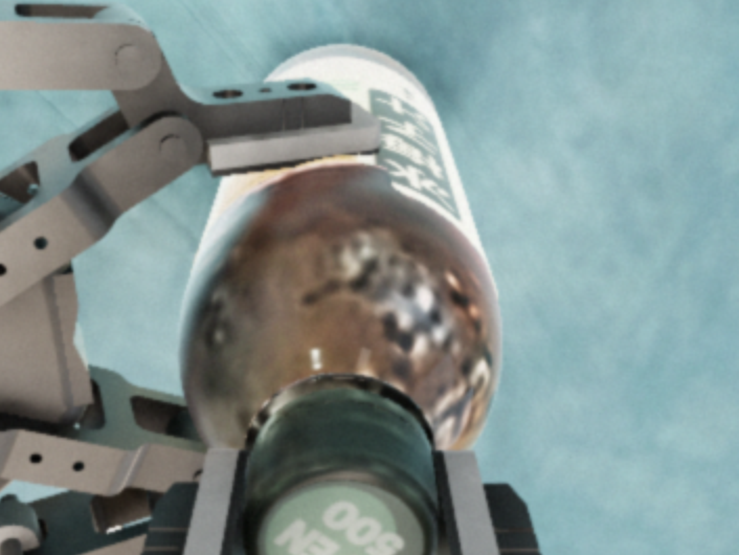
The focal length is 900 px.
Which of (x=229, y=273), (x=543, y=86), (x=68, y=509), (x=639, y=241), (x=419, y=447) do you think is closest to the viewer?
(x=419, y=447)

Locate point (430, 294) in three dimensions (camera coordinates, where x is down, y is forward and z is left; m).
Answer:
(0.003, 0.157, -0.010)

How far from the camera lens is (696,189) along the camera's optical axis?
0.32m

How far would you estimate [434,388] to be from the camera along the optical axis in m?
0.15

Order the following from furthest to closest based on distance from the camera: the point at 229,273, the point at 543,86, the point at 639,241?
the point at 639,241, the point at 543,86, the point at 229,273

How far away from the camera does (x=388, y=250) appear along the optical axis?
15.8 cm

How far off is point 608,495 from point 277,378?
26.6 centimetres

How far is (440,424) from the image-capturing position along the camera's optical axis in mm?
157

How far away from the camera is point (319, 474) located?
5.00 inches

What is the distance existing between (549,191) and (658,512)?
0.15 m

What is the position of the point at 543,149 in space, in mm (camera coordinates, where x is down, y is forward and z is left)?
(-44, 311, -59)

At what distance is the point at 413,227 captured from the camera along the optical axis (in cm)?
16.5

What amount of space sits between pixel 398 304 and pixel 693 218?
0.674ft

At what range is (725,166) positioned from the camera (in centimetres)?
31.6

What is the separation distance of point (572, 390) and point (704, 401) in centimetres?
5.3

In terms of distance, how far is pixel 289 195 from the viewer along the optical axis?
17.1cm

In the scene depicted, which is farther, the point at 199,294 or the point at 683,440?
the point at 683,440

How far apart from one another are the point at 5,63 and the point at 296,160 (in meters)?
0.06

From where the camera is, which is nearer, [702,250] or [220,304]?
[220,304]

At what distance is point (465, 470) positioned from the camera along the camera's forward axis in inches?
5.51

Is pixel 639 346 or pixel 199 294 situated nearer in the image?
pixel 199 294

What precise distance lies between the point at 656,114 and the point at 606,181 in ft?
0.09

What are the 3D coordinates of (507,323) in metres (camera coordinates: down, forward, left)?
(0.017, 0.341, -0.052)
